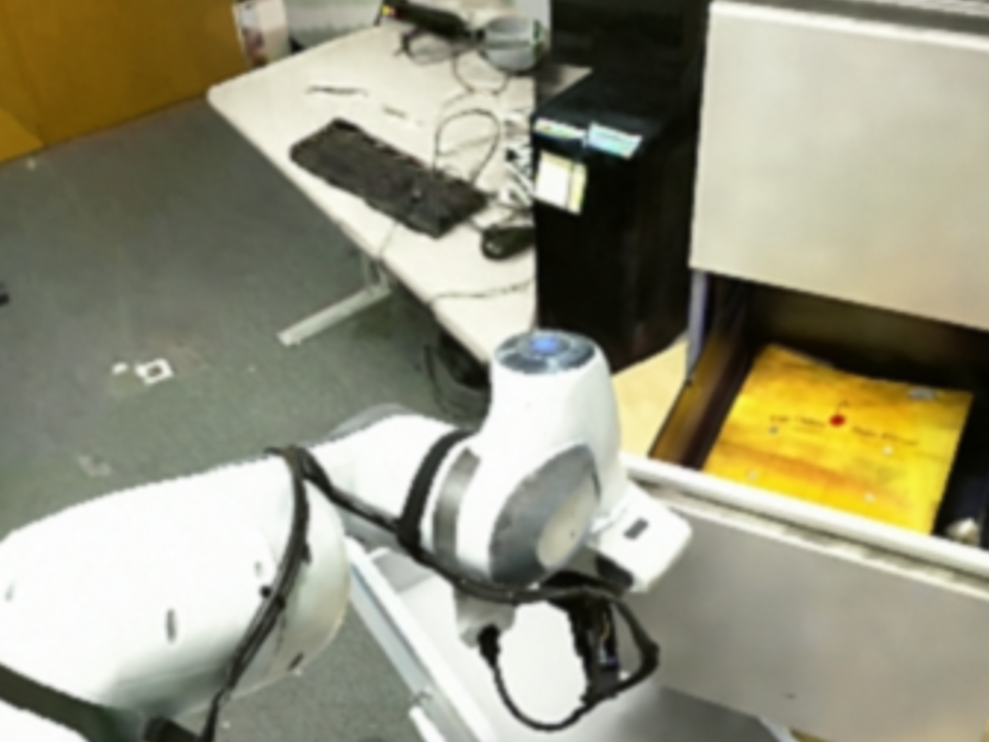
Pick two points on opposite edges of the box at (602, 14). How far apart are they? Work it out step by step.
True span ≈ 21.1 cm
Edges: (550, 8), (699, 25)
Span in the image = √((699 − 550)² + (25 − 8)²) = 150 px
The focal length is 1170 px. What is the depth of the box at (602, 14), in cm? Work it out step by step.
Distance = focal length × true span / span in the image = 1170 × 21.1 / 150 = 164.6 cm
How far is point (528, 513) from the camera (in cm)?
73.4
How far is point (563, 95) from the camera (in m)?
1.645
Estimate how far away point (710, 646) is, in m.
1.110
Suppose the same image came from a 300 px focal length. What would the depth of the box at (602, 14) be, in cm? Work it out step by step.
Distance = focal length × true span / span in the image = 300 × 21.1 / 150 = 42.2 cm
